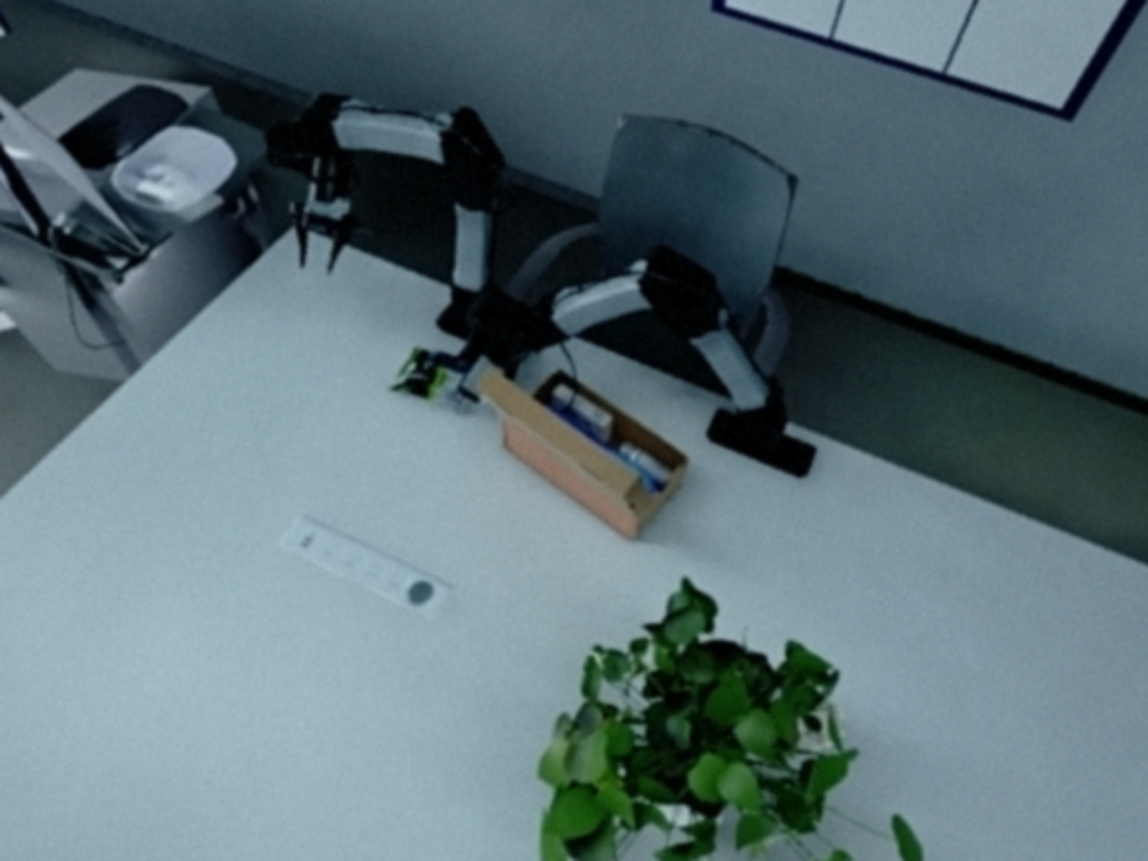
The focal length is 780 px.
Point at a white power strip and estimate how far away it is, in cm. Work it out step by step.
Location: (399, 581)
Endpoints: (289, 528), (444, 603)
Size in pixels = √((444 − 289)² + (603 − 528)²) = 172 px
Physical size ≈ 29.5 cm
Distance from the camera = focal length × physical size ÷ size in pixels = 780 × 29.5 ÷ 172 = 133.8 cm
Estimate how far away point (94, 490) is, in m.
1.300
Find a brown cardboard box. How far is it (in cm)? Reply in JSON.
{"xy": [563, 441], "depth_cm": 114.5}
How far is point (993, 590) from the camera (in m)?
1.328
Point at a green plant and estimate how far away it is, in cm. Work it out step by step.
Location: (724, 688)
Endpoints: (552, 738), (858, 751)
Size in pixels = √((858 − 552)² + (751 − 738)²) = 306 px
Physical size ≈ 36.5 cm
Distance from the camera = focal length × physical size ÷ size in pixels = 780 × 36.5 ÷ 306 = 93.0 cm
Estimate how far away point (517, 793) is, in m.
1.092
